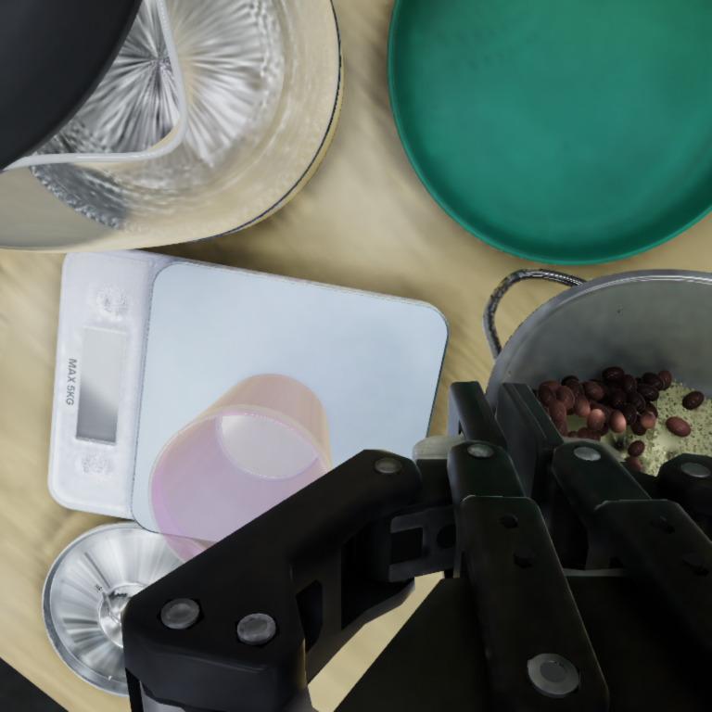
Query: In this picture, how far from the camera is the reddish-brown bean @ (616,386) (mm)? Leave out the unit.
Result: 218
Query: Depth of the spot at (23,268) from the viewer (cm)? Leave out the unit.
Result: 34.8
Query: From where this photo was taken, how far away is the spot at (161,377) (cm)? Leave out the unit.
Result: 33.4
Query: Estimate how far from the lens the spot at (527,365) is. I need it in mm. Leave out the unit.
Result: 201
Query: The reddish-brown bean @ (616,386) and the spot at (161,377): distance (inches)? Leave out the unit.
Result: 8.6
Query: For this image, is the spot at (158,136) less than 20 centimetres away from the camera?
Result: no
